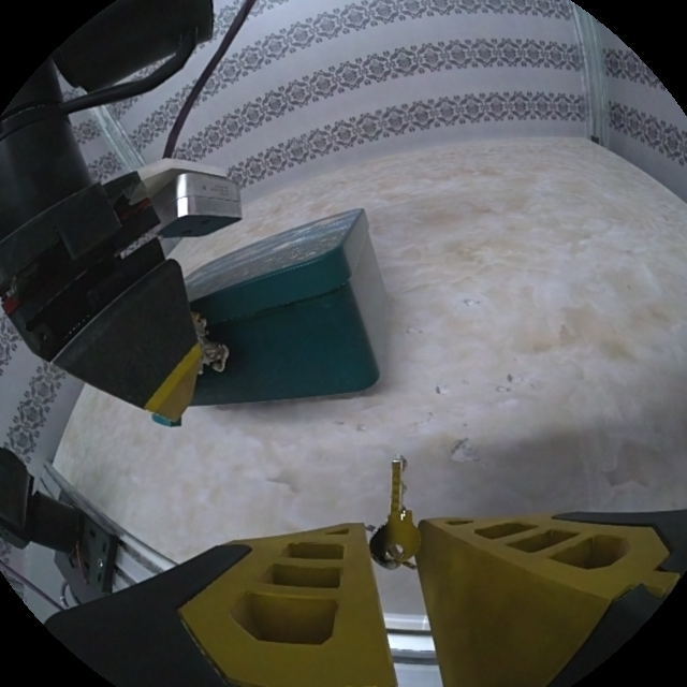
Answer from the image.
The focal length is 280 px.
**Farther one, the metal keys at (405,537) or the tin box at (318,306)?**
The tin box is further.

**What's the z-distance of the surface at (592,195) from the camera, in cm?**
Close to 23.0 centimeters.

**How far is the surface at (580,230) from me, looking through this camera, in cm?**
Its depth is about 20.4 centimeters.

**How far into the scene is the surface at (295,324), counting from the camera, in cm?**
12.9 centimeters from the camera.

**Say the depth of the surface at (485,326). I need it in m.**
The surface at (485,326) sits about 0.184 meters away.

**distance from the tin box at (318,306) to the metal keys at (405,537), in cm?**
It comes to 9.4 centimeters.

